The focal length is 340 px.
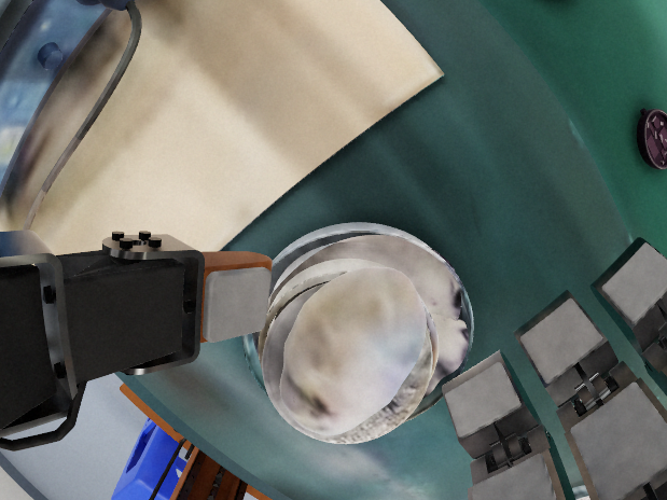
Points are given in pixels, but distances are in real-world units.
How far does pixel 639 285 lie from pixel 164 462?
103.0 centimetres

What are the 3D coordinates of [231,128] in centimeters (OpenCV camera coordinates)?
(-5.0, -5.9, 15.3)

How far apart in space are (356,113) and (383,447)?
206mm

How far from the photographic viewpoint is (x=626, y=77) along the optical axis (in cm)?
13.8

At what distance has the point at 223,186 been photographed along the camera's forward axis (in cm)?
16.0

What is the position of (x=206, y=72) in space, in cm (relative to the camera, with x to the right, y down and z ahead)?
(-6.4, -8.8, 14.6)

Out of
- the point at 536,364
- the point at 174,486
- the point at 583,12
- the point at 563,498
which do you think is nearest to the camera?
the point at 563,498

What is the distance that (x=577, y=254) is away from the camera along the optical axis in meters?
0.166

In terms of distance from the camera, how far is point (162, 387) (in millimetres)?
198

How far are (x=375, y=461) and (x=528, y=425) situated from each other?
144 millimetres

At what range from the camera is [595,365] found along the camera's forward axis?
0.298 ft

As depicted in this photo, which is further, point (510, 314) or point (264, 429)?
point (264, 429)

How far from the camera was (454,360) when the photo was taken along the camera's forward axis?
16.6 cm

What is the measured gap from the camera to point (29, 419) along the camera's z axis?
0.163 ft

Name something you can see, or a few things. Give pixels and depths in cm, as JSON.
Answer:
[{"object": "thin cord", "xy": [121, 67], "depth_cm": 11.9}]

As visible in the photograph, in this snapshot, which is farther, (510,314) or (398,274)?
(510,314)

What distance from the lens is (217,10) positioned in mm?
137

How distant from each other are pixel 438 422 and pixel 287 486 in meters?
0.127
